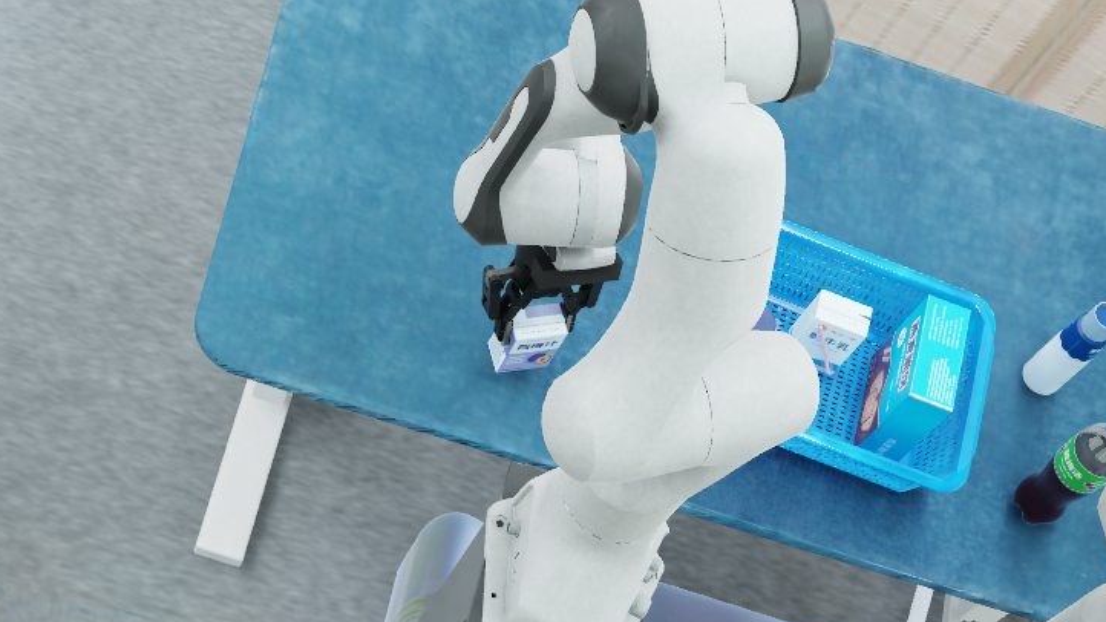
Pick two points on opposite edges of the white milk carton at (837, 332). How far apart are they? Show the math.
True span: about 7.3 cm
Opposite edges: (807, 307), (856, 348)
Span in pixels = sqrt((856 - 807)^2 + (348 - 307)^2) = 64 px
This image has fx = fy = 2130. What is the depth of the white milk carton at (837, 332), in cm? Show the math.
Depth = focal length * true span / span in pixels = 2130 * 7.3 / 64 = 243.0 cm
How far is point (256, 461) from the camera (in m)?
3.09
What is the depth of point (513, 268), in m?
2.28
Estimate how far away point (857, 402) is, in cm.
250.7
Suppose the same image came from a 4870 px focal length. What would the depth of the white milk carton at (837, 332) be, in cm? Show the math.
Depth = focal length * true span / span in pixels = 4870 * 7.3 / 64 = 555.5 cm
